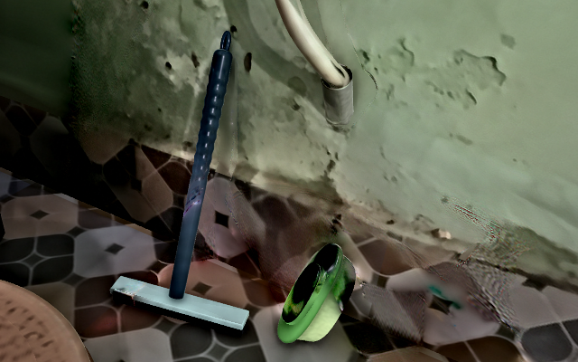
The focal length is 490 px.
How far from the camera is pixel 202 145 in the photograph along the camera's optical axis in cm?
74.6

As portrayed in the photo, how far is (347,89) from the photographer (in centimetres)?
62.3

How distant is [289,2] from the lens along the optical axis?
0.562 meters

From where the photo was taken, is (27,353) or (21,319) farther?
(21,319)

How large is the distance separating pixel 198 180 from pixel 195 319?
226 millimetres

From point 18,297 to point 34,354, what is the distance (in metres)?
0.057

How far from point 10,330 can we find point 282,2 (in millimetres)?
423

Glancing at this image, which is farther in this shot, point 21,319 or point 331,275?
point 331,275

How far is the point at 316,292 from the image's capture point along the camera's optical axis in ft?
2.434

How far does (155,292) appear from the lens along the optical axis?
2.637ft

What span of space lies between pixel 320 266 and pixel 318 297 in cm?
4.8

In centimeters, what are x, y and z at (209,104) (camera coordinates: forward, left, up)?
(73.6, 12.0, 11.4)

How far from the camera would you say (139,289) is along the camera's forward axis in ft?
2.648

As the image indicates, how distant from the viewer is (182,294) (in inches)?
31.25

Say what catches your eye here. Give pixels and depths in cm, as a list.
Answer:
- sink drain pipe (300, 31): 57.9 cm
- grey drain pipe (338, 99): 63.6 cm

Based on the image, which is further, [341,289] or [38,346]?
[341,289]

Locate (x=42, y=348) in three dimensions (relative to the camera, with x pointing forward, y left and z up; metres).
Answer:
(0.321, 0.161, -0.109)

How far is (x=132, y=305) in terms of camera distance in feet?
2.666
